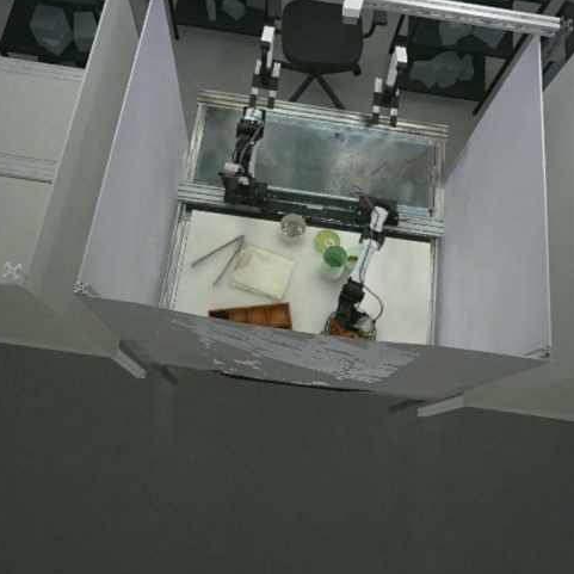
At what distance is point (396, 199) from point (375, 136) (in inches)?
13.97

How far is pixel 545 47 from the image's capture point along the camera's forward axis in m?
1.741

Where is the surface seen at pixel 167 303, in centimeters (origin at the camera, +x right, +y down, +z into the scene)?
(-51.6, 7.2, 234.8)

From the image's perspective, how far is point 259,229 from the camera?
97.15 inches

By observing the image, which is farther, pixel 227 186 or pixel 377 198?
pixel 377 198

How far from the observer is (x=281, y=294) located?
2.365 meters

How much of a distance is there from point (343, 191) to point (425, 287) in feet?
1.925

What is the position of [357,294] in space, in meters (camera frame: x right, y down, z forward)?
(0.267, 0.027, 2.056)

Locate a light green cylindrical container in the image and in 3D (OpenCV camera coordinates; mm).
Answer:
(332, 259), at (204, -124, 2437)

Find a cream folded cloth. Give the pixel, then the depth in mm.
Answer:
(259, 277), 2384 mm

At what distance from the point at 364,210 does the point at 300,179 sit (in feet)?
1.107

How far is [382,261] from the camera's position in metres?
2.460

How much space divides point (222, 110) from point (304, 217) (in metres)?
0.682

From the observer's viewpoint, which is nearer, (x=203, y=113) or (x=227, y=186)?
(x=227, y=186)

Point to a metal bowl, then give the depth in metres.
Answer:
(292,235), 2.460 metres

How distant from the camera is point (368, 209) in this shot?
2509 millimetres

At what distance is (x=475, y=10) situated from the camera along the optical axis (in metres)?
1.672

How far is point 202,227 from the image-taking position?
2452mm

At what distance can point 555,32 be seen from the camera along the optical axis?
168.7cm
